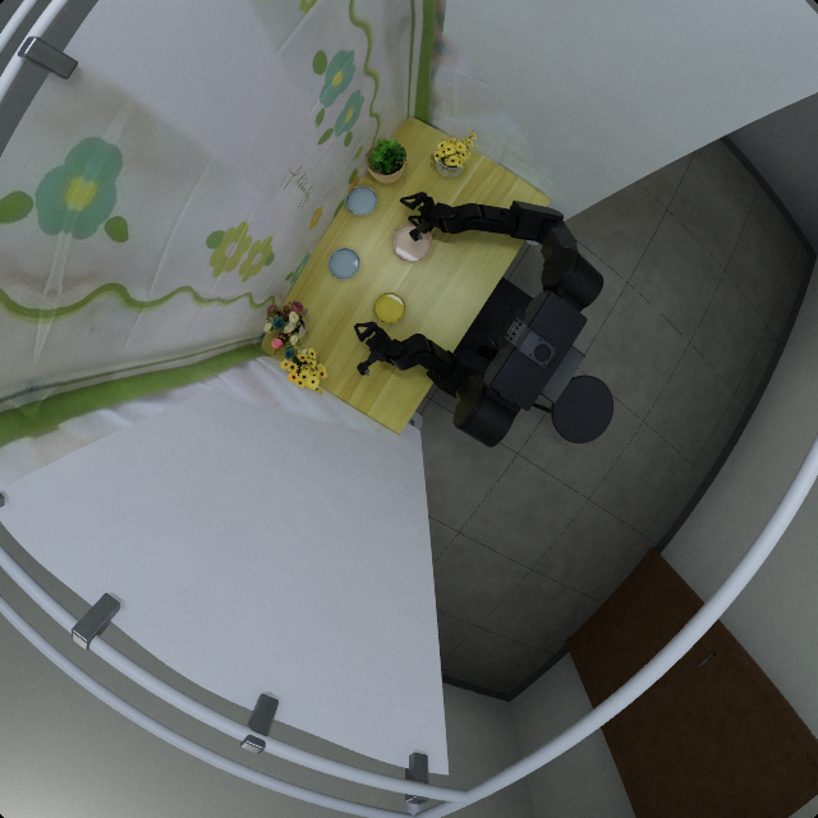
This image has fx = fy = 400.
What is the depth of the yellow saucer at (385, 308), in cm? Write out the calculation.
True size: about 11.0 cm
Edge pixels: (378, 319), (401, 296)
Apparent size = sqrt((401 - 378)^2 + (319 - 296)^2) = 33 px
Depth = focal length * true size / apparent size = 400 * 11.0 / 33 = 133.3 cm
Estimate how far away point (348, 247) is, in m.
1.265
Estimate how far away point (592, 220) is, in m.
1.899
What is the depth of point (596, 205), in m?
1.876
